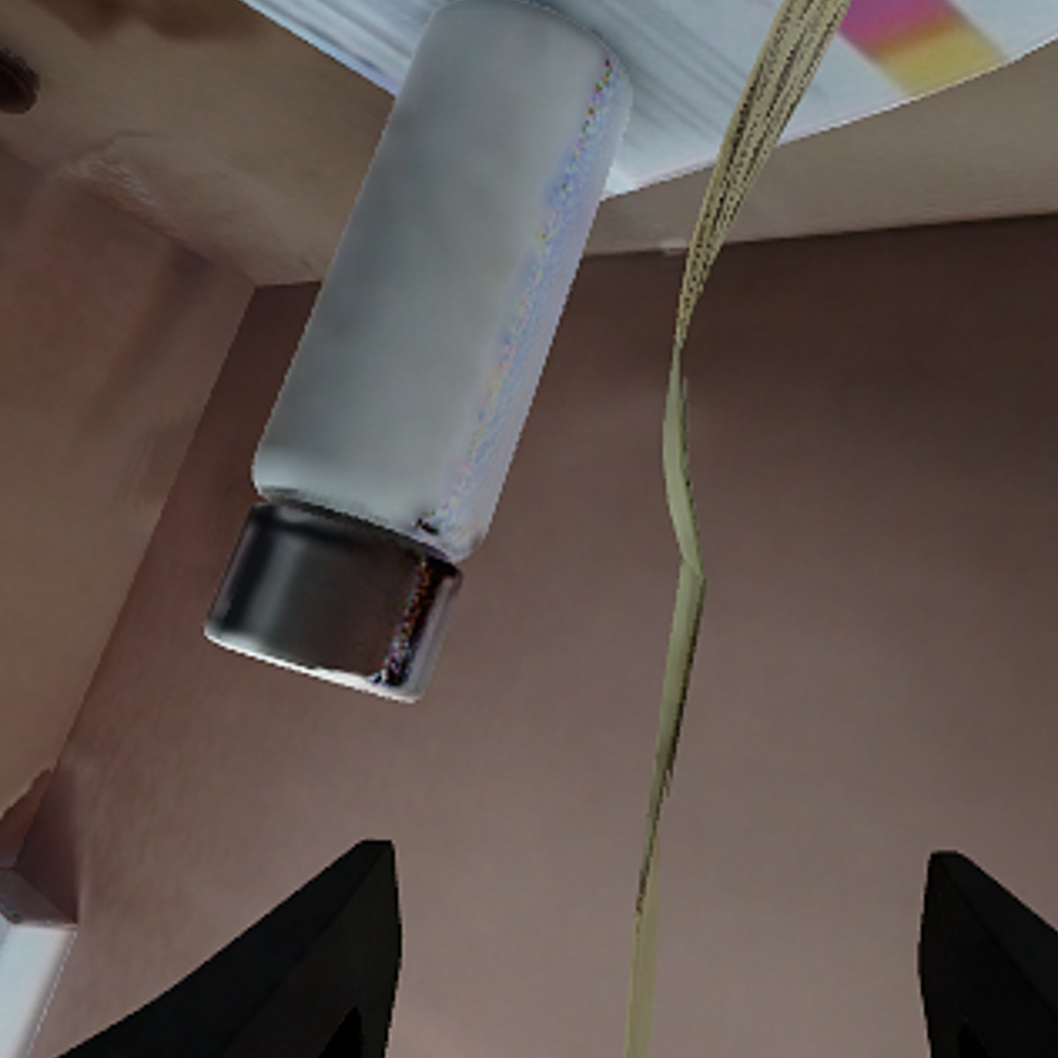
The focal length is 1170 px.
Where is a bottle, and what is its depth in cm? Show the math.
Position in the image: (383, 423)
Edge pixels: (358, 528), (538, 4)
Size in pixels = sqrt((538 - 358)**2 + (528 - 4)**2) = 554 px
True size ~ 15.0 cm
Distance = focal length * true size / size in pixels = 1170 * 15.0 / 554 = 31.7 cm
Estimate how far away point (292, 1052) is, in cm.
8.2
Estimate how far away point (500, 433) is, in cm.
30.9
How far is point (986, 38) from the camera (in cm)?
27.8
